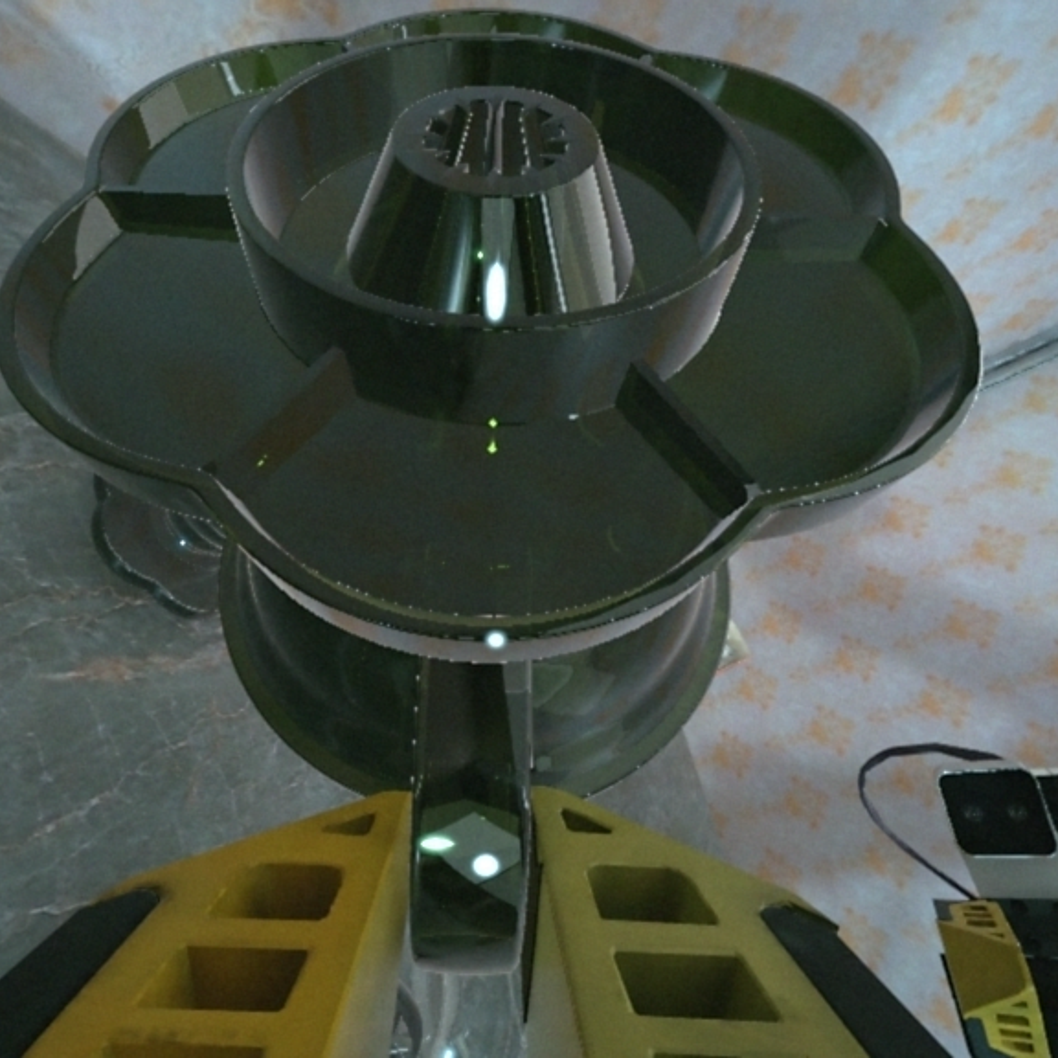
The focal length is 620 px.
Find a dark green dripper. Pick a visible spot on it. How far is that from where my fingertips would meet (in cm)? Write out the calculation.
Where the fingertips would meet: at (467, 819), depth: about 8.8 cm
Dark green dripper: at (711, 349), depth: about 6.3 cm
Forward = object depth - fingertip depth = 6.3 - 8.8 = -2.5 cm
Right of the fingertips: about 2.5 cm
Down from the fingertips: about -6.0 cm
Distance = sqrt(forward^2 + right^2 + down^2) = sqrt((-2.5)^2 + 2.5^2 + (-6.0)^2) = 7.0 cm
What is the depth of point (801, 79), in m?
0.418
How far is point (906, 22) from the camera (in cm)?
39.8
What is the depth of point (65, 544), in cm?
26.1
